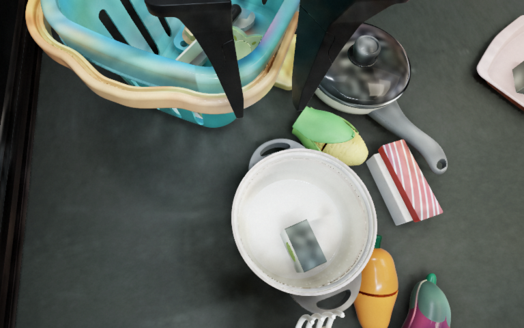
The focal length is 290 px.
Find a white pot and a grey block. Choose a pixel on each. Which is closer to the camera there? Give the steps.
White pot: pixel (344, 209), depth ≈ 28.1 cm
Grey block: pixel (301, 250), depth ≈ 23.7 cm
Compare the depths: 23.7 < 28.1
Closer to the camera: grey block
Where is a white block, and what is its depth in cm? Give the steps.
Location: (374, 167)
Edge pixels: (371, 156), (404, 223)
Size in the image = √((404 − 371)² + (223 − 156)²) = 75 px
True size ≈ 7.2 cm
Distance from the camera = focal length × true size ÷ size in the image = 290 × 7.2 ÷ 75 = 27.8 cm
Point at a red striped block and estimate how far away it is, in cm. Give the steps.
Location: (398, 150)
Edge pixels: (389, 143), (429, 217)
Size in the image = √((429 − 389)² + (217 − 143)²) = 84 px
True size ≈ 7.7 cm
Distance from the camera = focal length × true size ÷ size in the image = 290 × 7.7 ÷ 84 = 26.6 cm
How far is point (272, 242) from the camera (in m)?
0.27
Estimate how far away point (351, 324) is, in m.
0.26
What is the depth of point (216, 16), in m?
0.10
